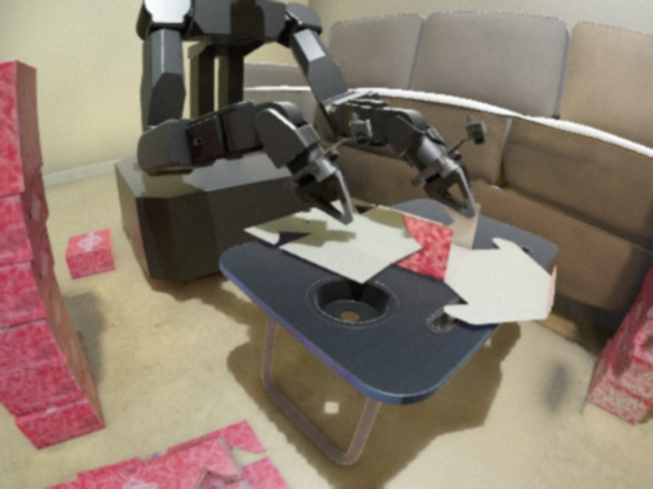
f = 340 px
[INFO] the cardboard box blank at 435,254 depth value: 41cm.
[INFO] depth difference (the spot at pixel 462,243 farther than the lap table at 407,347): 22cm.
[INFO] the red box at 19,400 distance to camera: 30cm.
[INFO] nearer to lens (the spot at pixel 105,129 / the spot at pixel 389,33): The spot at pixel 389,33.
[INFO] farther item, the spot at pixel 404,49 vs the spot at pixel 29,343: The spot at pixel 404,49.
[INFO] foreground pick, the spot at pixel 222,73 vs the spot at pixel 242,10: The spot at pixel 242,10.
